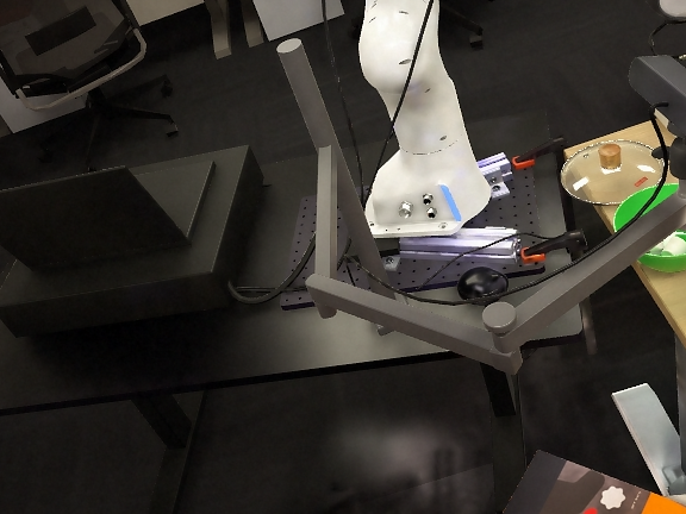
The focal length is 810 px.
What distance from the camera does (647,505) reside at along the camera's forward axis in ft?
3.588

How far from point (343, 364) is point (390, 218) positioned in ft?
0.879

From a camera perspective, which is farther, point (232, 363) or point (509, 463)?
point (509, 463)

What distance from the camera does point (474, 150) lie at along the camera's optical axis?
159.6cm

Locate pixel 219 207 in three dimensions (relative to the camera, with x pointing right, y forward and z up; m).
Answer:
(-0.234, 1.537, 0.094)

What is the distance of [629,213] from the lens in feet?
4.042

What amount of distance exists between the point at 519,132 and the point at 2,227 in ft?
3.229

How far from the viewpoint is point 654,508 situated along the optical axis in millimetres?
1087

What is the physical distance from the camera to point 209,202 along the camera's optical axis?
1560 millimetres

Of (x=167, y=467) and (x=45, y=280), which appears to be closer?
(x=45, y=280)

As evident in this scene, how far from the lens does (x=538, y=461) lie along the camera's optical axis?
1.193m

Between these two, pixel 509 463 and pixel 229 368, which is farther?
pixel 509 463

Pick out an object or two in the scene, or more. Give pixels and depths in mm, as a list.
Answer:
- open laptop computer (24,229): 1441 mm

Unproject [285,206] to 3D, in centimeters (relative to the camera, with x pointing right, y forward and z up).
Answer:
(-11.8, 165.0, 10.3)

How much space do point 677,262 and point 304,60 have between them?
591mm

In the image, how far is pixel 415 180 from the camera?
131.7 centimetres

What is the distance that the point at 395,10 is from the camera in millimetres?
1120

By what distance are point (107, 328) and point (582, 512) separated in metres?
0.907
